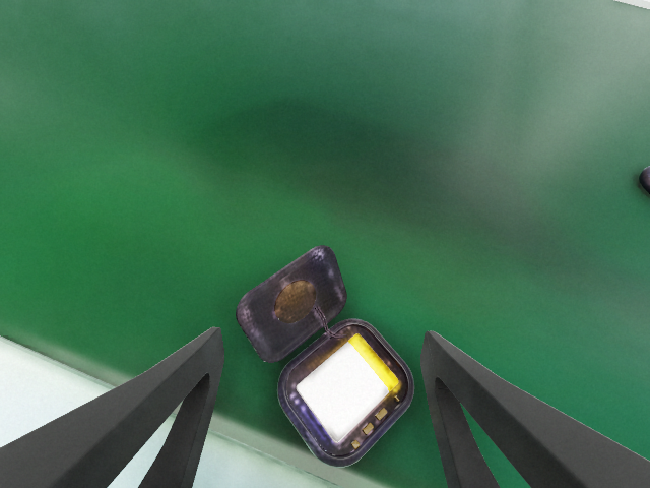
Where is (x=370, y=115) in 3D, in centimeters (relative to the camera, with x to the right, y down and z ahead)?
(3.1, -8.8, 22.3)

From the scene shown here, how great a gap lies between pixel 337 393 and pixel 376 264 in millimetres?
66

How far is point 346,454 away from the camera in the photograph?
0.116m

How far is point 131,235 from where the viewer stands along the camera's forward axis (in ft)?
0.531

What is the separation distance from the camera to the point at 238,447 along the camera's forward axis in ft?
0.380

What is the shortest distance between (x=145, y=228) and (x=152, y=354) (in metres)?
0.064

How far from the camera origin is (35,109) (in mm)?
199

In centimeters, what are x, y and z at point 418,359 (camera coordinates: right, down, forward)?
(4.2, 5.1, 14.4)

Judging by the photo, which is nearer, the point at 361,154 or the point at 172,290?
the point at 172,290

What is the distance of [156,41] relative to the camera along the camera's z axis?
244 mm

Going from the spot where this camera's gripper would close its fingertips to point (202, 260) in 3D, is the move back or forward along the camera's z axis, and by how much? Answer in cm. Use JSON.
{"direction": "forward", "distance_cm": 4.5}

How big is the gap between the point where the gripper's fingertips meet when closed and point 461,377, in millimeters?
47

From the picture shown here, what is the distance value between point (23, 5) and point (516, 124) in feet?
1.258

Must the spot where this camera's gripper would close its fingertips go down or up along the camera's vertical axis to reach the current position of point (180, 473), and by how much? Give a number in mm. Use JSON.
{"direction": "down", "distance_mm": 25}

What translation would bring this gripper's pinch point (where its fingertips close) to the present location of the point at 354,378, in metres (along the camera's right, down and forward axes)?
(0.012, 0.019, 0.015)

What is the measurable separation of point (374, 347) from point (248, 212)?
94mm

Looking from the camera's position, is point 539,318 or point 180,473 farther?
point 539,318

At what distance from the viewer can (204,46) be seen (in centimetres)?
24.6

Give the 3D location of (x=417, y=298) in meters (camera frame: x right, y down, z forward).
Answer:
(0.045, 0.026, 0.158)

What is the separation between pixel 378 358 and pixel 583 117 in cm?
24.7

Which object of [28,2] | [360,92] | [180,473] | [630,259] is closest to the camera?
[180,473]

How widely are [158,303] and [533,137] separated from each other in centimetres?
25.4

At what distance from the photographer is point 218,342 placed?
0.108 m

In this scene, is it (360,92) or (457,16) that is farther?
(457,16)

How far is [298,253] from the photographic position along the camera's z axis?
0.540ft

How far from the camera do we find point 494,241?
0.179 m

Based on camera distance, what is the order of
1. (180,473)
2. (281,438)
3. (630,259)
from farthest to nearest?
1. (630,259)
2. (281,438)
3. (180,473)
